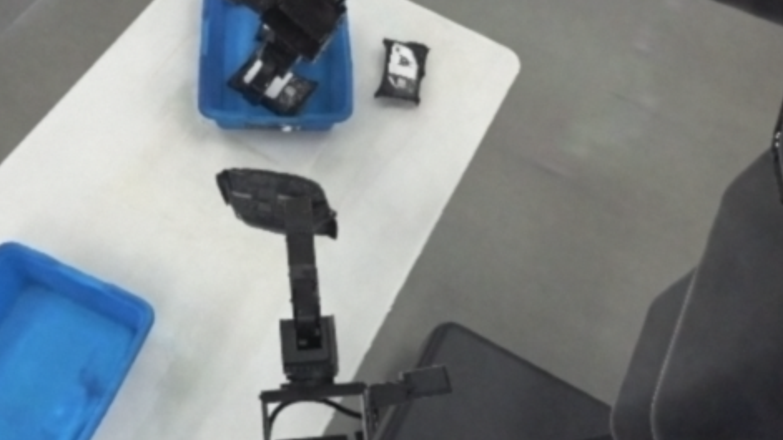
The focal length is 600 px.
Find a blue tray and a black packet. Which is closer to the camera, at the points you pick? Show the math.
Blue tray: at (25, 372), depth ≈ 81.6 cm
Black packet: at (253, 188), depth ≈ 59.4 cm
Depths: 59.4 < 81.6
Closer: black packet
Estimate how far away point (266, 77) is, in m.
0.88
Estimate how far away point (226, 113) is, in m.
0.91
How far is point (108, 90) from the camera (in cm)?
100.8
